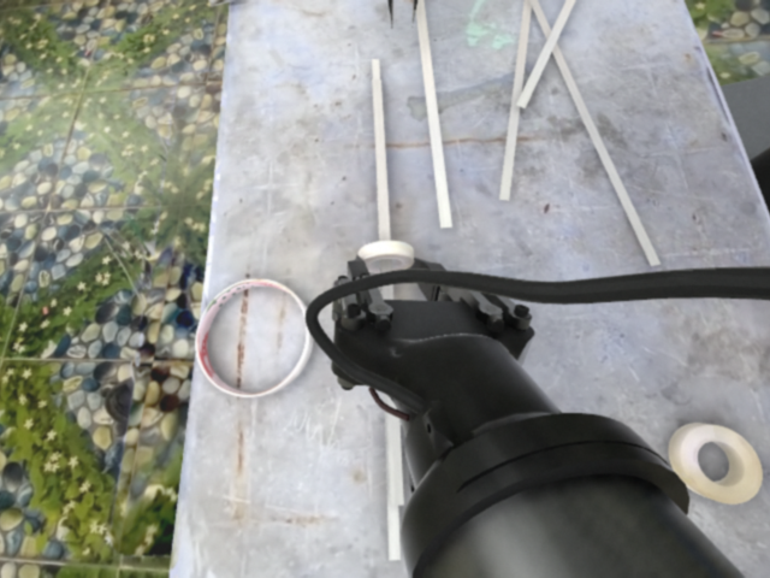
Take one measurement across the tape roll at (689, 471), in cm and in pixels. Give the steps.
True size ≈ 4.4 cm
Edge pixels: (704, 497), (727, 427)
Apparent size = √((727 - 704)² + (497 - 427)²) = 74 px
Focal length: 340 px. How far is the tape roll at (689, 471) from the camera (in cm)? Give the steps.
Distance from the camera = focal length · true size / apparent size = 340 · 4.4 / 74 = 20.2 cm
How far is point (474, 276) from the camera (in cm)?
9.3
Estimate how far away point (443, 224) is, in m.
0.274
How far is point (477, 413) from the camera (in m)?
0.094
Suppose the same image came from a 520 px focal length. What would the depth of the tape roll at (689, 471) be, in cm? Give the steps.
Distance from the camera = focal length · true size / apparent size = 520 · 4.4 / 74 = 30.9 cm
